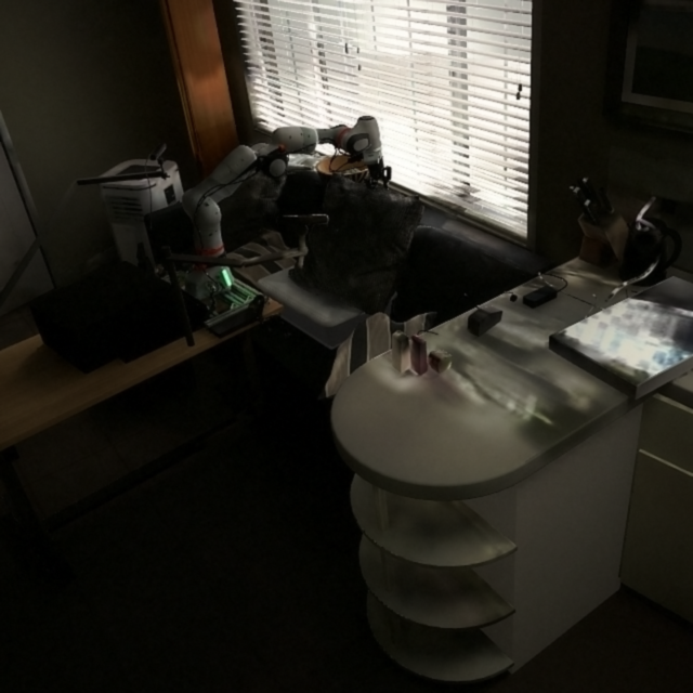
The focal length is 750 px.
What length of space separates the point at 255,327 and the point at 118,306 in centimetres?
81.8

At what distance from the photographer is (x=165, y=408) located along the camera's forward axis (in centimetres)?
377.6

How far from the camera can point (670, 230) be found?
2.372 m

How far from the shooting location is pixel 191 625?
2.690 meters

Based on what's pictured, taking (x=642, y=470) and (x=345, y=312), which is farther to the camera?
(x=345, y=312)

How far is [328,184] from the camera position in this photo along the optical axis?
3526mm

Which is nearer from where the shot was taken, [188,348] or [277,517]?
[188,348]

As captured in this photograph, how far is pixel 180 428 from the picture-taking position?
3.633 metres

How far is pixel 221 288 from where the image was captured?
3.079 metres

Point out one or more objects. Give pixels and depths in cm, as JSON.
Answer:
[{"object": "plastic storage box lid", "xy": [280, 286], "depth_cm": 345.8}, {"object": "kitchen knives", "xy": [591, 194], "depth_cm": 249.5}, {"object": "dark grey pillow", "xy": [375, 262], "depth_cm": 318.8}]

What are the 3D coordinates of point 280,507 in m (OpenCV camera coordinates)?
(-0.272, 0.667, 3.126)

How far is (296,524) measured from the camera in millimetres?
3037

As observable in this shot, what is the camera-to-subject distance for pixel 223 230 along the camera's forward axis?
4039 millimetres

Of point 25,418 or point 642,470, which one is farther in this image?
point 25,418

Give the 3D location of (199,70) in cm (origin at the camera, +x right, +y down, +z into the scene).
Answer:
(-86.5, -162.4, 444.2)

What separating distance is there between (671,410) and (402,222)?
1.436m

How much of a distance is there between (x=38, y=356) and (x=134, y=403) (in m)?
0.902

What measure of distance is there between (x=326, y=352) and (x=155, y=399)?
1076mm
